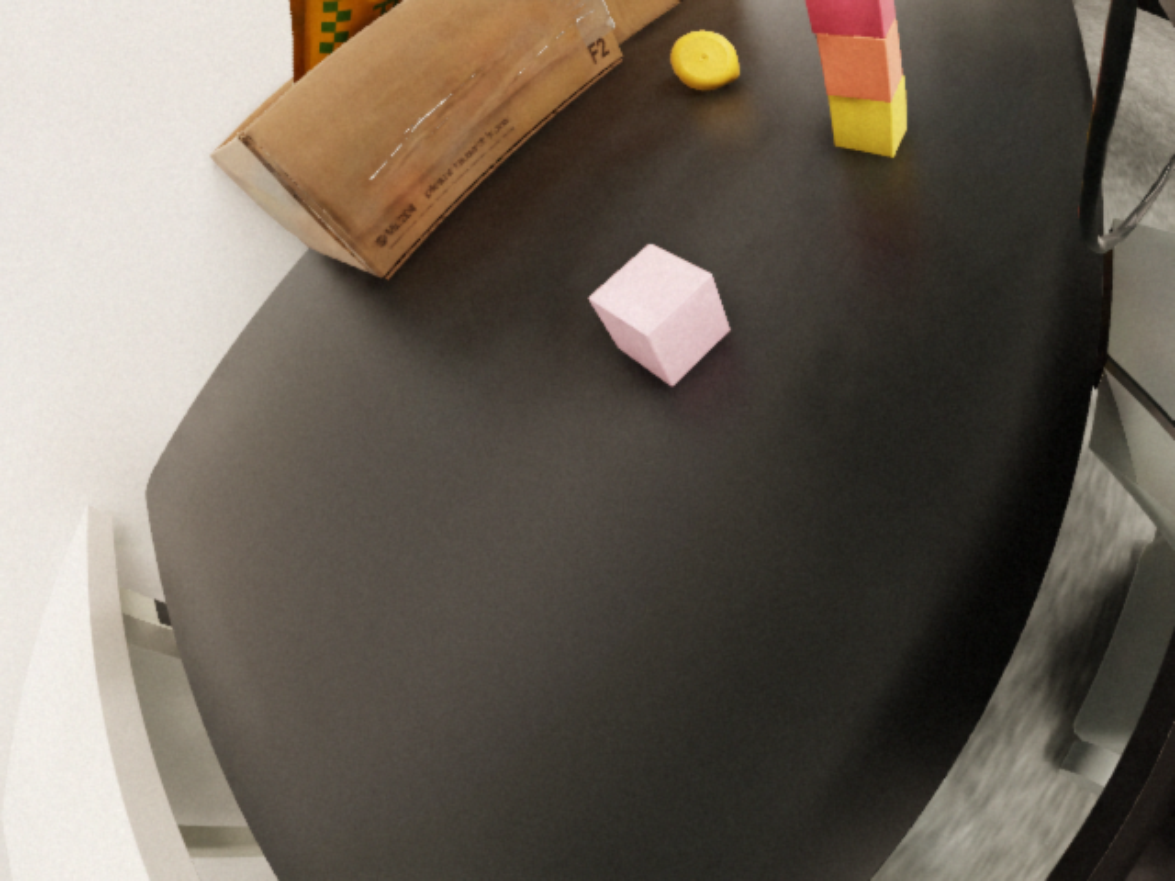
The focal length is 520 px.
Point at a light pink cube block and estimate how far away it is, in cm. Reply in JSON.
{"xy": [682, 316], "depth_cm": 18.1}
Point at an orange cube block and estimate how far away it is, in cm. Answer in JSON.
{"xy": [852, 66], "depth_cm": 18.1}
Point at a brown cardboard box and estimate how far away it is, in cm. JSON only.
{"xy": [342, 138], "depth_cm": 26.2}
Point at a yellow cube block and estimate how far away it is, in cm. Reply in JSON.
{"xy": [869, 133], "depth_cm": 21.0}
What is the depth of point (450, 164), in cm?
32.8
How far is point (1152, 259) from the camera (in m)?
0.202
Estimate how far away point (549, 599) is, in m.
0.181
